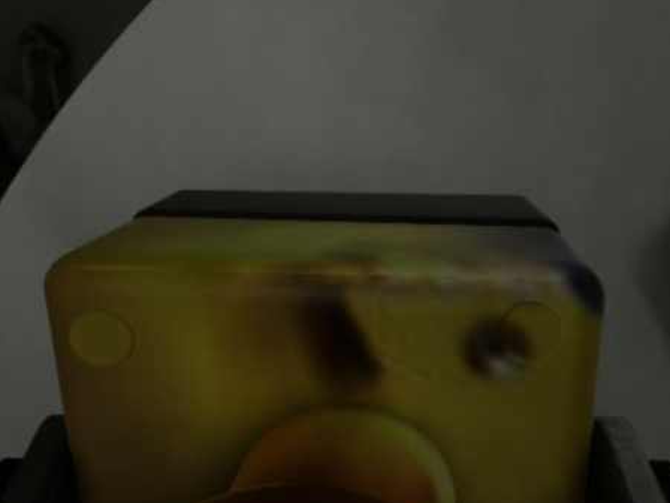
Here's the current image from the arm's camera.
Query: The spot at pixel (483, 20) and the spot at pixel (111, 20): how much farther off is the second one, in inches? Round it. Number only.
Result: 28
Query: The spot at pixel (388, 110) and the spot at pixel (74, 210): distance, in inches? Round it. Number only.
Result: 5
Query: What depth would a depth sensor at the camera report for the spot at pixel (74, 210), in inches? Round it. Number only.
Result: 9
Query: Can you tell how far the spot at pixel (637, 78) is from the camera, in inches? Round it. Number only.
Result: 8
